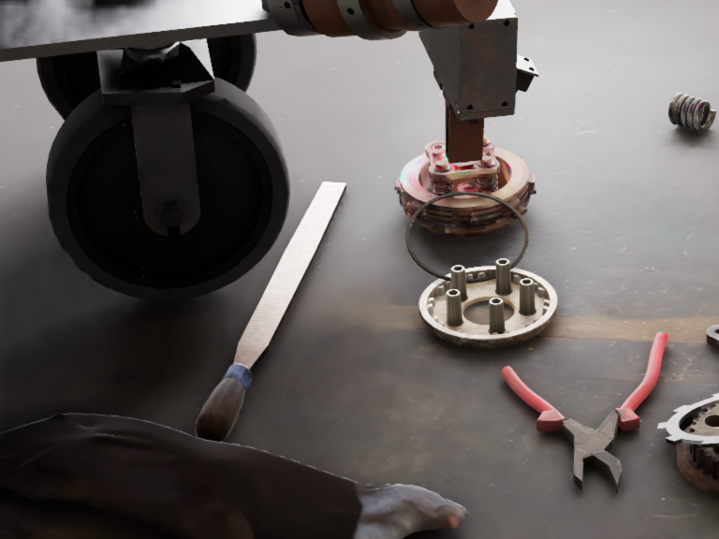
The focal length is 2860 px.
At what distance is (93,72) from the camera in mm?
2426

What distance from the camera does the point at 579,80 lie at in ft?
8.368

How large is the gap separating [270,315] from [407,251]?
152mm

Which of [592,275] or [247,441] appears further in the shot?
[592,275]

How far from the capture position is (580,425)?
2.072 metres

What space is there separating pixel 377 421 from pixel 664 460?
215 millimetres

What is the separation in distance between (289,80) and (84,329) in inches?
17.10

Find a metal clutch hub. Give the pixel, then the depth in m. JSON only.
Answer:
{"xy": [534, 298], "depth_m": 2.209}

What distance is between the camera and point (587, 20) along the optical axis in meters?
2.651

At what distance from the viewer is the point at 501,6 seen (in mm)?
2123

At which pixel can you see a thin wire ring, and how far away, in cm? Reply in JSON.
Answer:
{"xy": [509, 207], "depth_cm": 229.8}

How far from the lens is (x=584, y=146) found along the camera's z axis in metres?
2.446

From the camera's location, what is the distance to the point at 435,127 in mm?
2490

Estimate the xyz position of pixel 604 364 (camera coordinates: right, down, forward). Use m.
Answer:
(0.184, 0.072, 2.155)

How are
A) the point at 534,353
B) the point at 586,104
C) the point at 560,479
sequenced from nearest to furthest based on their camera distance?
the point at 560,479 < the point at 534,353 < the point at 586,104

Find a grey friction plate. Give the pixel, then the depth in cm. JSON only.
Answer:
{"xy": [678, 419], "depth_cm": 206.6}

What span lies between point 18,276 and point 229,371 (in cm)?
26.2

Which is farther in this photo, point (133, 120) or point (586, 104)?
point (586, 104)

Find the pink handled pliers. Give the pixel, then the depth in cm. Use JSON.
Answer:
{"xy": [584, 448], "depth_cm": 204.7}

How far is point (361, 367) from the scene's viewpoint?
2171mm

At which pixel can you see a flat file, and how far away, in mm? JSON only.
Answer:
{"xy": [274, 301], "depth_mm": 2239}

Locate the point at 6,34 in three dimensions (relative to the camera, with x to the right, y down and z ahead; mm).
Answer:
(-253, -168, 2047)
